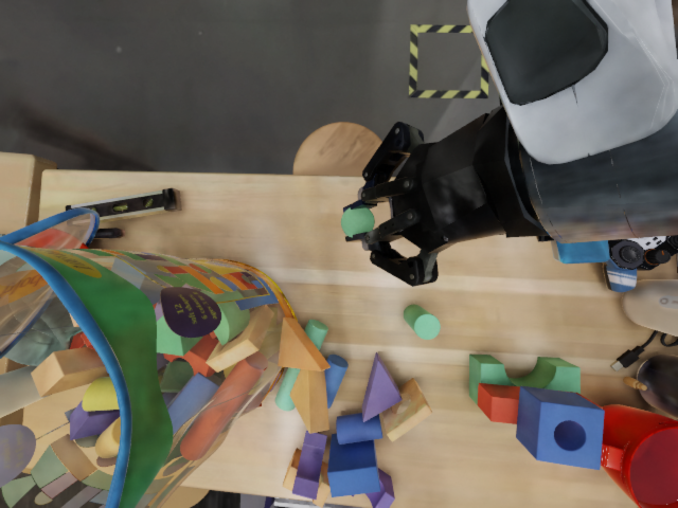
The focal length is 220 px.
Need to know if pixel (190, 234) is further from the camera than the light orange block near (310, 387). Yes
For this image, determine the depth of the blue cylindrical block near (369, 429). 367mm from the camera.
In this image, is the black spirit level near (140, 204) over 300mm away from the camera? Yes
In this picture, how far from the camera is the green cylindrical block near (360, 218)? Roughly 245mm from the viewpoint.
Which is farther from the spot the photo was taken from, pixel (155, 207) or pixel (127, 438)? pixel (155, 207)
